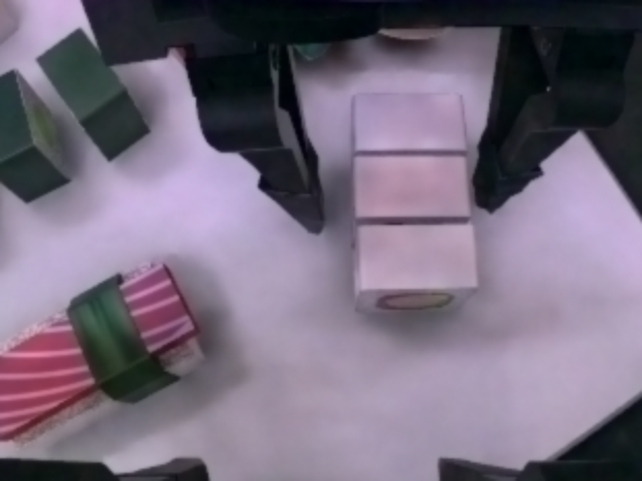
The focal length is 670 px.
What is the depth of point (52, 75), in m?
0.212
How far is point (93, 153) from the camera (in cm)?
24.5
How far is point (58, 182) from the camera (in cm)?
23.7
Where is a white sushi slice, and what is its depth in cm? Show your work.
Pixel: (424, 265)
Endpoints: (355, 269), (476, 266)
Apparent size = √((476 - 355)² + (269 - 266)²) = 121 px
True size ≈ 3.7 cm
Distance = focal length × true size / apparent size = 670 × 3.7 / 121 = 20.5 cm
